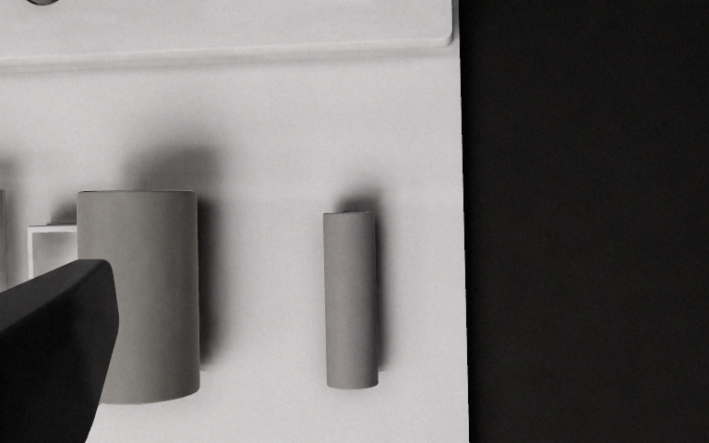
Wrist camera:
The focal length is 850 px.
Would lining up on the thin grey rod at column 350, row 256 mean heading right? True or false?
False
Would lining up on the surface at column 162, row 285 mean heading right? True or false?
False
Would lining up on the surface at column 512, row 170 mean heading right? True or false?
True
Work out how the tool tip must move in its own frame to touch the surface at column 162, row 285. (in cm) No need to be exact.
Left: 6 centimeters, down: 5 centimeters and forward: 10 centimeters
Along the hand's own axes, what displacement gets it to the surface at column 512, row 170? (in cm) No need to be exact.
Right: 3 centimeters, down: 3 centimeters and forward: 14 centimeters
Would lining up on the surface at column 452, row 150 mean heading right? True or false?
True
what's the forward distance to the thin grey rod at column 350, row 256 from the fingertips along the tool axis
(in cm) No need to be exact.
12 centimeters
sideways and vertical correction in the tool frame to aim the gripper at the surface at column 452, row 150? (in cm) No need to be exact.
Right: 2 centimeters and down: 3 centimeters
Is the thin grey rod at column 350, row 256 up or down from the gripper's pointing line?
Down
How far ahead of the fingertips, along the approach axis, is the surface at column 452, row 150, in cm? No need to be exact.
14 centimeters
